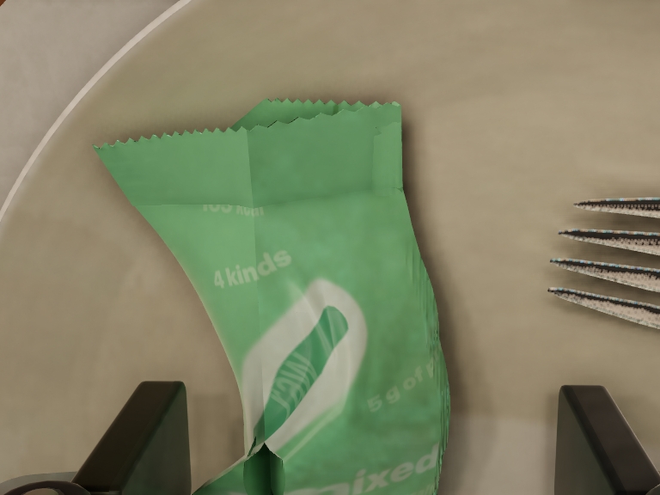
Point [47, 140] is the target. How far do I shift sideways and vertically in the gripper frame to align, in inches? Left by 2.1 in; up by 1.9 in
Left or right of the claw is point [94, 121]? Left
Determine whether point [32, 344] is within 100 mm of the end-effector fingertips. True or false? True
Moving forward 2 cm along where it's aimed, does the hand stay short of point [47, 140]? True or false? False
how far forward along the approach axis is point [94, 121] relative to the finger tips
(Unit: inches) 0.3 in
